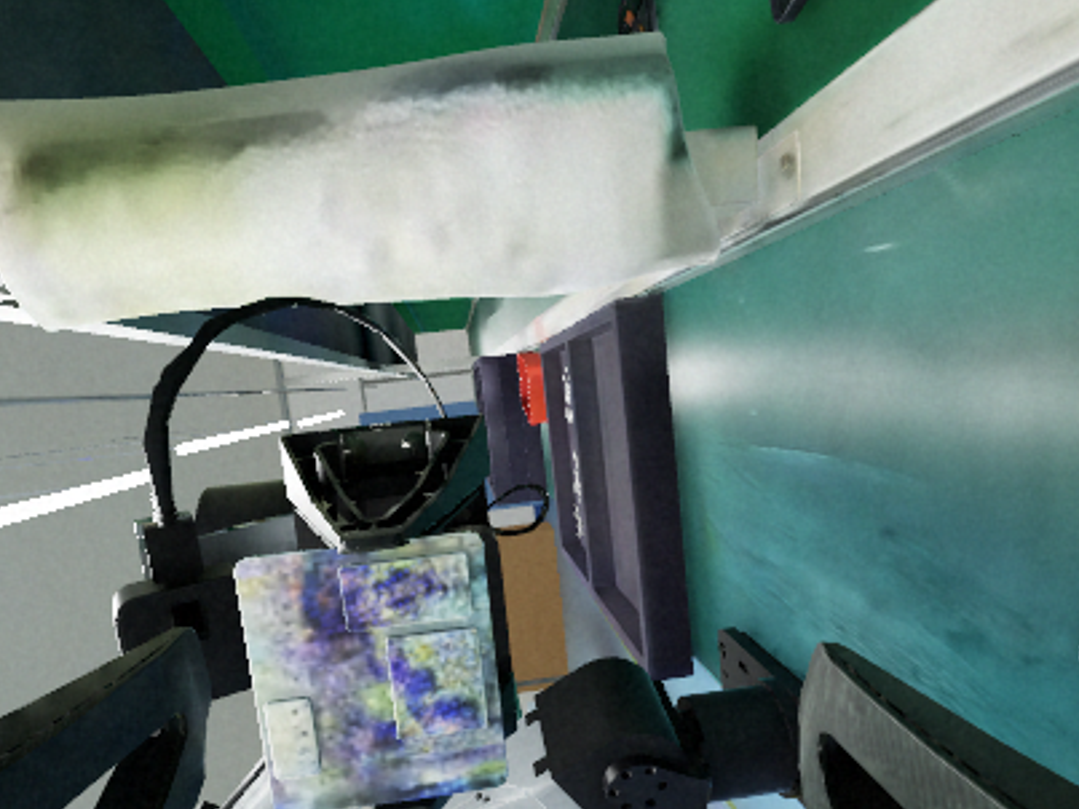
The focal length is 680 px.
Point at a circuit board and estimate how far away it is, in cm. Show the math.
Position in the image: (336, 735)
Edge pixels: (254, 689), (495, 659)
Size in pixels = sqrt((495 - 254)^2 + (689 - 659)^2) = 243 px
Physical size ≈ 5.8 cm
Depth = focal length * physical size / size in pixels = 680 * 5.8 / 243 = 16.2 cm
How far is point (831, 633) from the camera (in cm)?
38.1
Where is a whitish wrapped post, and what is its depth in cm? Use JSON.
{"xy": [30, 218], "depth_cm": 33.5}
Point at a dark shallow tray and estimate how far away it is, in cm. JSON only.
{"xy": [638, 507], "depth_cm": 62.0}
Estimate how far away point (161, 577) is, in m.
0.232
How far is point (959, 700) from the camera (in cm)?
28.3
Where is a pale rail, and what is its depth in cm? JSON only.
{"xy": [1024, 12], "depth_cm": 20.9}
